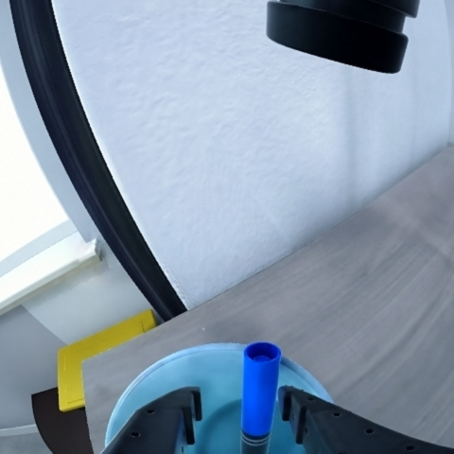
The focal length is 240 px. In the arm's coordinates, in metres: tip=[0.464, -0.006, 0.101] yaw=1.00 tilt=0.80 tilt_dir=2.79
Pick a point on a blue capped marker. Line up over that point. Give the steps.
Blue capped marker: pixel (253, 447)
Going straight down, the gripper lands at: (242, 406)
Error right in the image ≈ 0.001 m
Error up in the image ≈ -0.018 m
Image right, in the arm's axes = (cos(yaw), sin(yaw)) = (cos(1.00), sin(1.00)) = (0.540, 0.841)
Image up, in the arm's axes = (-sin(yaw), cos(yaw)) = (-0.841, 0.540)
Move = error right × image right + error up × image up = 0.001 × (0.540, 0.841) + (-0.018) × (-0.841, 0.540) = (0.016, -0.009) m
Target = tip + move = (0.464, -0.006) + (0.016, -0.009) = (0.480, -0.015) m
Length of the move = √(0.016² + (-0.009)²) = 0.018 m
Lined up before moving (within 0.02 m)? 0.018 < 0.02, so yes
